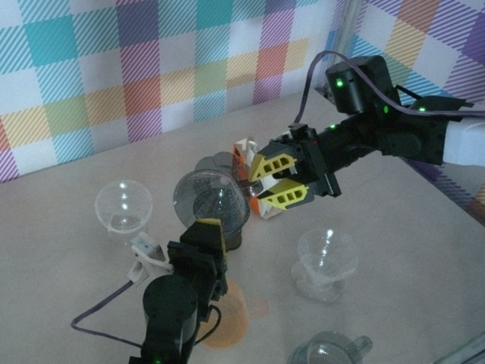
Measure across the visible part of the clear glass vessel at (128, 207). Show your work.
Actual size ≈ 10.4 cm
Opposite edges: (102, 224), (150, 194)
Apparent size = √((150 − 102)² + (224 − 194)²) = 57 px
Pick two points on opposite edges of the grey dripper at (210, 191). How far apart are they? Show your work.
Actual size ≈ 10.0 cm
Opposite edges: (187, 173), (246, 219)
Apparent size = √((246 − 187)² + (219 − 173)²) = 75 px
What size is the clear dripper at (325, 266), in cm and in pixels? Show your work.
Actual size ≈ 12.3 cm
Opposite edges: (317, 298), (335, 230)
Apparent size = √((335 − 317)² + (298 − 230)²) = 70 px
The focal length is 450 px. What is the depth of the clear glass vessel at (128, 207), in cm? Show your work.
Depth = focal length × actual size / apparent size = 450 × 10.4 / 57 = 82.1 cm
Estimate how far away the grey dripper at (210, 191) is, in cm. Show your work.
Depth = focal length × actual size / apparent size = 450 × 10.0 / 75 = 60.0 cm
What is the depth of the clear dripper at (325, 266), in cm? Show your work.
Depth = focal length × actual size / apparent size = 450 × 12.3 / 70 = 79.1 cm
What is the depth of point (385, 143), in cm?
56.5
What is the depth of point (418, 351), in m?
0.733
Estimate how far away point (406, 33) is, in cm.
102.1
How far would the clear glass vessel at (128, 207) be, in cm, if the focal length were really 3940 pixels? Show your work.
Depth = focal length × actual size / apparent size = 3940 × 10.4 / 57 = 718.9 cm
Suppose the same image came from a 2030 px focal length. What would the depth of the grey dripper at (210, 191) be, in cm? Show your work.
Depth = focal length × actual size / apparent size = 2030 × 10.0 / 75 = 270.7 cm
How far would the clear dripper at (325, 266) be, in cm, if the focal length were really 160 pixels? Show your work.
Depth = focal length × actual size / apparent size = 160 × 12.3 / 70 = 28.1 cm
